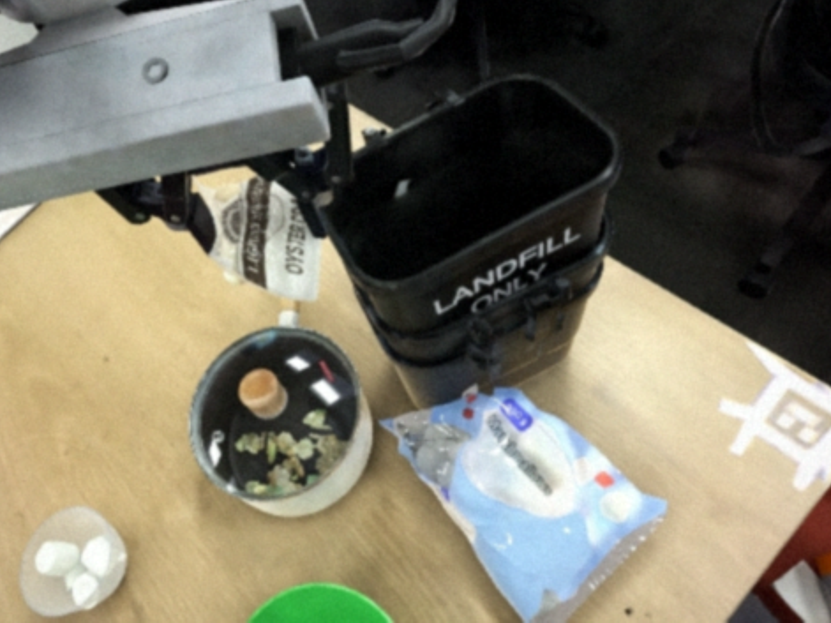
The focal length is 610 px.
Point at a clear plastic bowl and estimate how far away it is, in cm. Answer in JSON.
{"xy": [46, 590], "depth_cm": 57.8}
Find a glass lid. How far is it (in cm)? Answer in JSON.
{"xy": [269, 438], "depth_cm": 53.4}
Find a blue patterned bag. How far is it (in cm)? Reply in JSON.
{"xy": [553, 532], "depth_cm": 47.7}
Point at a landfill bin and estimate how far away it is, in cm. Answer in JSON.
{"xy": [512, 212], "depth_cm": 55.3}
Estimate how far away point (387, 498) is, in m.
0.58
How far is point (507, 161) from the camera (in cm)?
50.5
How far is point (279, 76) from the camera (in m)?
0.16
